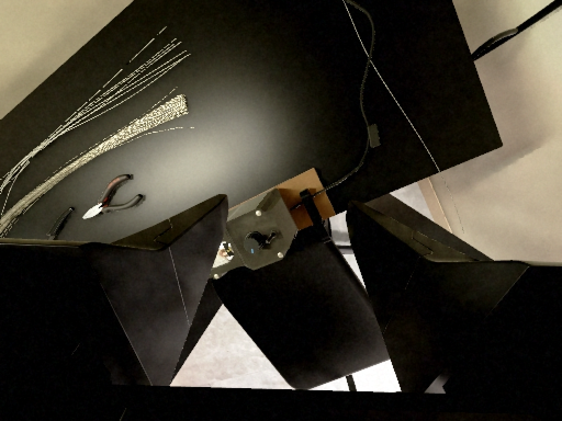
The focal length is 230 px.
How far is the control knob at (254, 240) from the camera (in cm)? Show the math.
Real span: about 2.2 cm
Edges: (246, 249), (261, 234)
Apparent span = sqrt((261 - 246)^2 + (249 - 234)^2) = 21 px
Distance from the camera = focal length * real span / apparent span = 230 * 2.2 / 21 = 24.1 cm
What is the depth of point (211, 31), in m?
0.304
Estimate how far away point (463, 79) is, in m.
0.270
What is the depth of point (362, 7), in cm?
26.2
